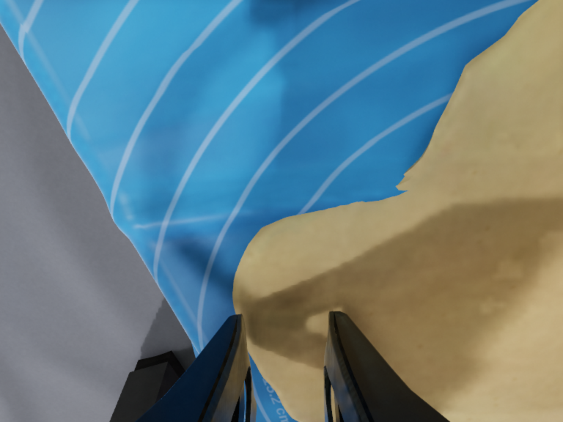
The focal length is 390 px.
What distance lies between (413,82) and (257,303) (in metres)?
0.062

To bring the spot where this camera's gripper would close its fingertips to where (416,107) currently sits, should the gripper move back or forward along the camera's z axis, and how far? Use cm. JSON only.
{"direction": "back", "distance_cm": 1.7}

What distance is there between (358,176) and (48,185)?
307 millimetres

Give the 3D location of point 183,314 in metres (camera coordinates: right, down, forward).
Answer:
(-0.026, 0.027, 0.104)

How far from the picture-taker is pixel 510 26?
0.073m

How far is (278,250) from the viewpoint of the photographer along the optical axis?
9.2cm

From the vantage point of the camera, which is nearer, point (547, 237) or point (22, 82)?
point (547, 237)

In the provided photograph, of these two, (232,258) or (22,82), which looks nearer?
(232,258)

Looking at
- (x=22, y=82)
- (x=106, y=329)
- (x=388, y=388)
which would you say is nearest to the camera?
(x=388, y=388)

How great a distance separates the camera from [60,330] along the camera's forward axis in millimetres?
386

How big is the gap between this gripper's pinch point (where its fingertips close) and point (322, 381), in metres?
0.026

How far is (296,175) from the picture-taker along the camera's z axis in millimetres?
85

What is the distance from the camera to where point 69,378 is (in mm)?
410

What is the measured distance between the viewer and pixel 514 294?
0.099 m

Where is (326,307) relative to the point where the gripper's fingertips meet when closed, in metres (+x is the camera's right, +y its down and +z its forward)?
(0.011, -0.006, 0.004)

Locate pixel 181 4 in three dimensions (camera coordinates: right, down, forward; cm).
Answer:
(-1.8, -3.7, 7.1)

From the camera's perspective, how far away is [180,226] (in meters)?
0.089

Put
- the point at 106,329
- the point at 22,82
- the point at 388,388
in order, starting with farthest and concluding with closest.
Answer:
the point at 106,329 → the point at 22,82 → the point at 388,388

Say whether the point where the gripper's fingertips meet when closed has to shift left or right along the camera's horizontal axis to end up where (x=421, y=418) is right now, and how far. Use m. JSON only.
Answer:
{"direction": "right", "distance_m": 0.018}

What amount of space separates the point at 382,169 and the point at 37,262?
14.21 inches

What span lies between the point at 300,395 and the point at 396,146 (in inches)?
3.01

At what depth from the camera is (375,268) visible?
9.4 centimetres

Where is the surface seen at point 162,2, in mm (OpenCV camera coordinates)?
(-21, -37, 71)

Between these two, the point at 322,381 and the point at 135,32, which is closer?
the point at 135,32

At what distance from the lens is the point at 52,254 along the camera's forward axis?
34.5cm

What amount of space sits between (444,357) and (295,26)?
9.2 cm

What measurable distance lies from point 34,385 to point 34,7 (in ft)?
1.516
